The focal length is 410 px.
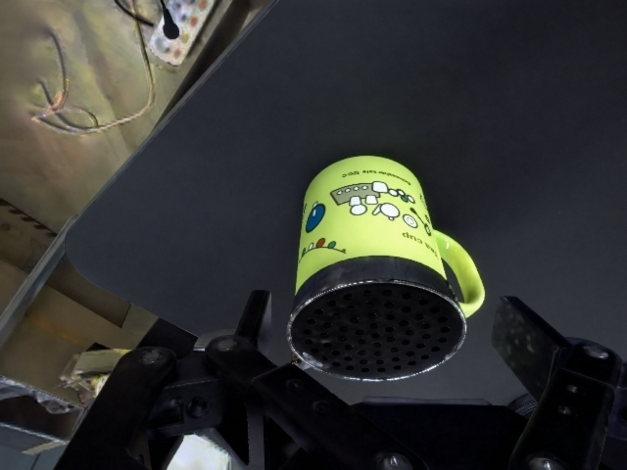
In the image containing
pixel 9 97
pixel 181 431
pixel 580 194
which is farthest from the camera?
pixel 9 97

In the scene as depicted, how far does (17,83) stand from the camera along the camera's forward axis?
100.6 cm

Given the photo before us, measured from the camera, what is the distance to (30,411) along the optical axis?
135.0 cm

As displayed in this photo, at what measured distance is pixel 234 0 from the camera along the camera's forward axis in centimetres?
83.5

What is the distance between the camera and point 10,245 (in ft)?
4.03

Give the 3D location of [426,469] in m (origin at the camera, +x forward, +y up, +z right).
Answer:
(0.067, -0.039, 0.019)

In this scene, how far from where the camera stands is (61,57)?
95.7 cm

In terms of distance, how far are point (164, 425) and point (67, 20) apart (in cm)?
107.8

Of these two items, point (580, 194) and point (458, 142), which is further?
point (580, 194)

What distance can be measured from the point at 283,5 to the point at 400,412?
0.19 metres

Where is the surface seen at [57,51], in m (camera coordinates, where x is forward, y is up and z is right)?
(0.948, 0.427, -0.595)

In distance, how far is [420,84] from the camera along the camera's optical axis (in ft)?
0.75

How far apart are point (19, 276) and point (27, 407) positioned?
489 mm

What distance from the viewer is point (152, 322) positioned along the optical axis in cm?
172.6

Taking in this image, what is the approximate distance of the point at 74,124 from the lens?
1.08m

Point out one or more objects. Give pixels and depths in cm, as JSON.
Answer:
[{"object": "black round drip tray", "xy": [358, 320], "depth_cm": 20.0}]

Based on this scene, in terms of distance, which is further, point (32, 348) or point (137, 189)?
point (32, 348)

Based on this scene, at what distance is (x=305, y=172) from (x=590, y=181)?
0.19 metres
